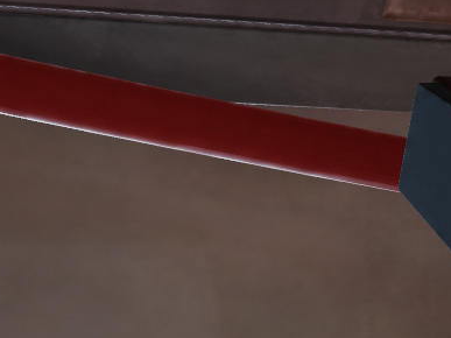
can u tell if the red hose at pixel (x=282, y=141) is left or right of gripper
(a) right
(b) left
a

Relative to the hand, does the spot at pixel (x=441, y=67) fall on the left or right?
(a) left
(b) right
b

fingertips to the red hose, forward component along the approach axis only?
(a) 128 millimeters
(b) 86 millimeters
b

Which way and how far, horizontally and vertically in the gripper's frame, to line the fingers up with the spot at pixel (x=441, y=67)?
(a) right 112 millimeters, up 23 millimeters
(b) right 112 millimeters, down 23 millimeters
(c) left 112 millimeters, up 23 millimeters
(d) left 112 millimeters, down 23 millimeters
b

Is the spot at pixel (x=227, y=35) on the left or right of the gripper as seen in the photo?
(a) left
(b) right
b

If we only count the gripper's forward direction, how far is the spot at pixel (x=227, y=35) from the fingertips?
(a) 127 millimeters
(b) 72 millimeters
a

